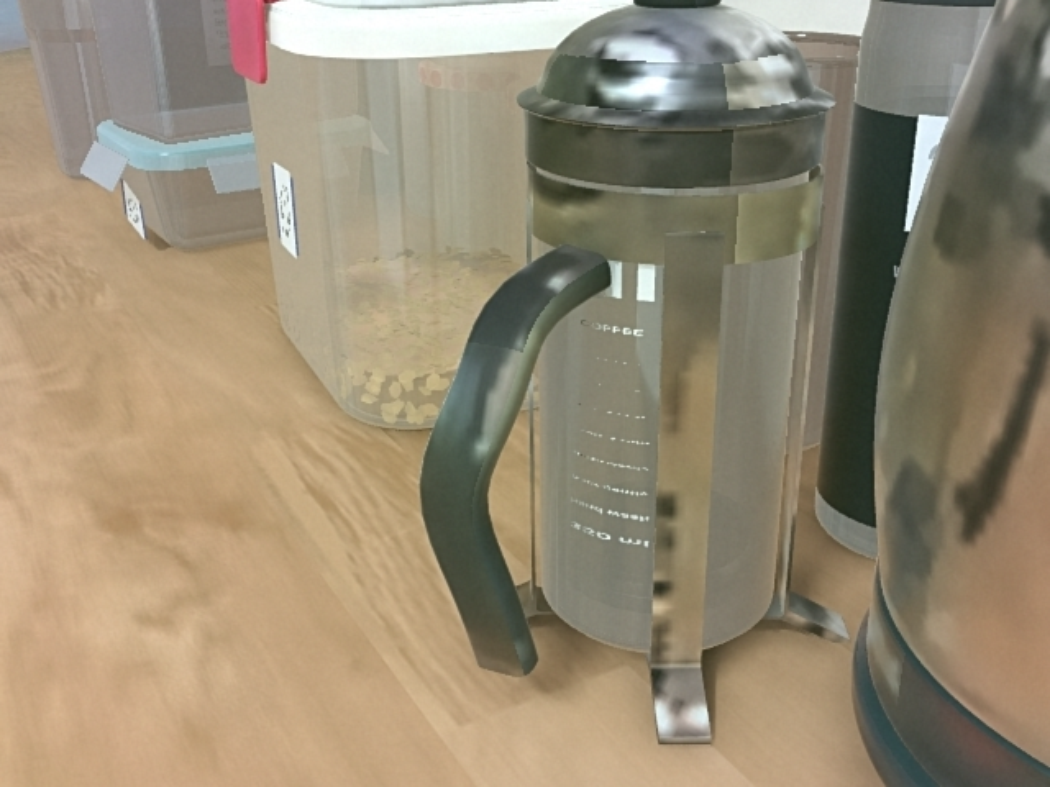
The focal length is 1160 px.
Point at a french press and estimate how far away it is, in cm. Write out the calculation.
Position in the image: (699, 99)
Edge pixels: (518, 94), (831, 94)
Size in the image = 831 - 518 = 313 px
Real size ≈ 6.5 cm
Distance from the camera = focal length · real size / size in the image = 1160 · 6.5 / 313 = 24.1 cm
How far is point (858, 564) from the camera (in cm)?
32.4
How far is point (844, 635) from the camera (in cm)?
29.1
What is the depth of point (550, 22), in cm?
36.0
